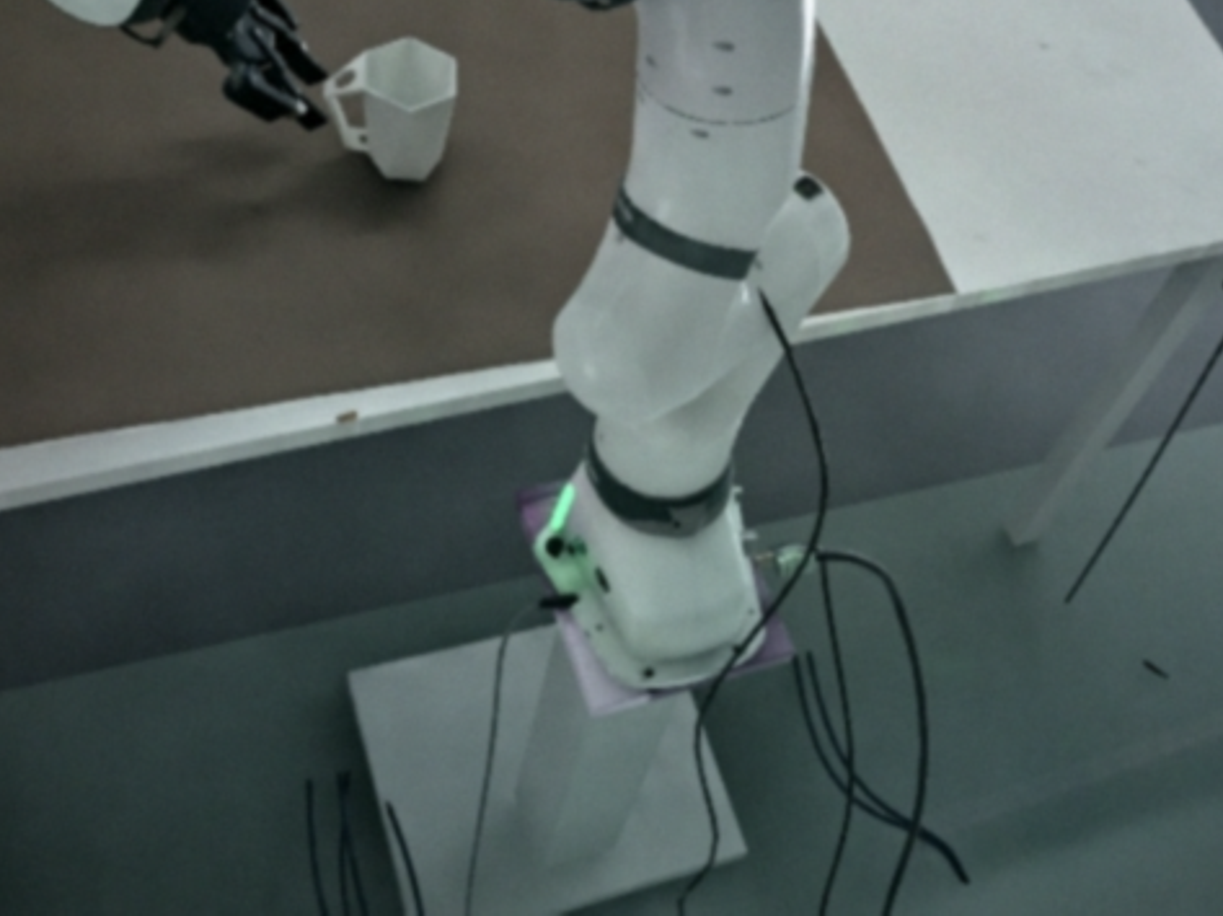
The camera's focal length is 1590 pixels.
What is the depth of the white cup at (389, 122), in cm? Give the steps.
Real size ≈ 11.7 cm
Edge pixels: (389, 44), (389, 178)
Size in pixels = 178 - 44 = 134 px
Depth = focal length * real size / size in pixels = 1590 * 11.7 / 134 = 138.8 cm
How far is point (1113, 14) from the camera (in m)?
1.810
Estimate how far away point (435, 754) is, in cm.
189.2
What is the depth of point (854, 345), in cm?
242.6
